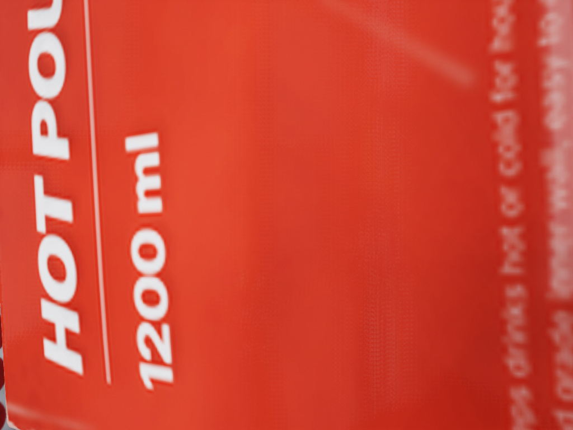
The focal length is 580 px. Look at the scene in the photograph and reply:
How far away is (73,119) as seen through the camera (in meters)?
0.092

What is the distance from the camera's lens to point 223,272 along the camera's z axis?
2.96 inches

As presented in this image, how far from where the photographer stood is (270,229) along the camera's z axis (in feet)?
0.232

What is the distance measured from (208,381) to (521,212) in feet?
0.151

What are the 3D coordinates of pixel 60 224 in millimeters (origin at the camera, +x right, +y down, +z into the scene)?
(-37, 2, 95)

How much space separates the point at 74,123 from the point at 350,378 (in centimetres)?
5.9

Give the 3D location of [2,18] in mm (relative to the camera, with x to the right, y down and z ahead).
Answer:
(-51, -35, 104)

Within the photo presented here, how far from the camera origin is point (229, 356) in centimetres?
7.5

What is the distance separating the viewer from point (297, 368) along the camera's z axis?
69mm

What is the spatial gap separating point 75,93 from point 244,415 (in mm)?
55

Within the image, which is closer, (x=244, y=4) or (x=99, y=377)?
(x=244, y=4)

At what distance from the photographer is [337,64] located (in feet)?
0.211

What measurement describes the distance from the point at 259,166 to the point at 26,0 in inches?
2.32

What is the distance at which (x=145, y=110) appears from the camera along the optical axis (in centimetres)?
8.2

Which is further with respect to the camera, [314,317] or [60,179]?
[60,179]

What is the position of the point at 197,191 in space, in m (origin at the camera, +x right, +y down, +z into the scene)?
(-0.012, -0.003, 0.077)

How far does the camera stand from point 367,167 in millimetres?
63

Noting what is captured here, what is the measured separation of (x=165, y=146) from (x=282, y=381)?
0.116 ft

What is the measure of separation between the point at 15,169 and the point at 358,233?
6.9 cm

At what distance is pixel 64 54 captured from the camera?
0.304 feet
